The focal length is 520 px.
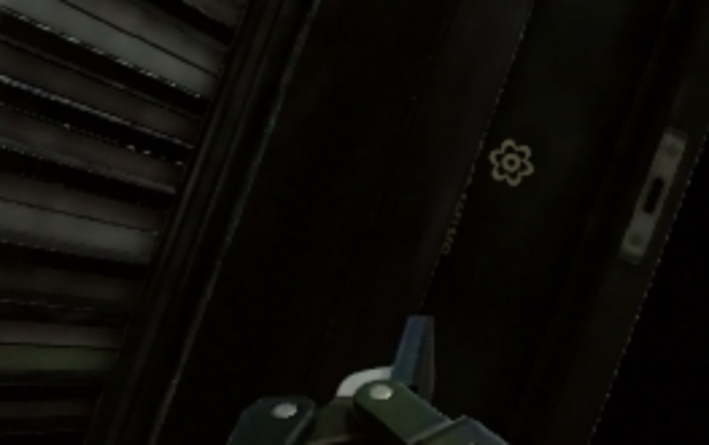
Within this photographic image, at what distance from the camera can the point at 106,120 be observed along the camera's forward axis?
0.953ft

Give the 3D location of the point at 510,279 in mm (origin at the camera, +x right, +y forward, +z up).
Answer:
(83, 249, -28)

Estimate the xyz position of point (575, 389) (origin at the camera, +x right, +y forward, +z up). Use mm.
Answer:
(93, 195, -68)

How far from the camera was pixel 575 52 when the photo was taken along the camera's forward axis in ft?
0.803

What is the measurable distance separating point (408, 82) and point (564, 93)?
3.05 inches

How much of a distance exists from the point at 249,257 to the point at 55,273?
102 mm

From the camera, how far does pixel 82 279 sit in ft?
1.034

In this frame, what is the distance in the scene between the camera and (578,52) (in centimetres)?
24.5

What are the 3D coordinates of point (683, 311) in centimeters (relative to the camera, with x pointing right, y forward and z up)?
(17.3, 23.7, -4.6)

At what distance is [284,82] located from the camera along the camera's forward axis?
0.288m

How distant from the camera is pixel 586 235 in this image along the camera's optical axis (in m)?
0.233

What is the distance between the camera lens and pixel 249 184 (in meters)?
0.282

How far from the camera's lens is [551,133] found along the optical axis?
0.808 ft

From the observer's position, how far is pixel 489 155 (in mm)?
251

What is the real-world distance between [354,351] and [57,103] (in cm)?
17.6
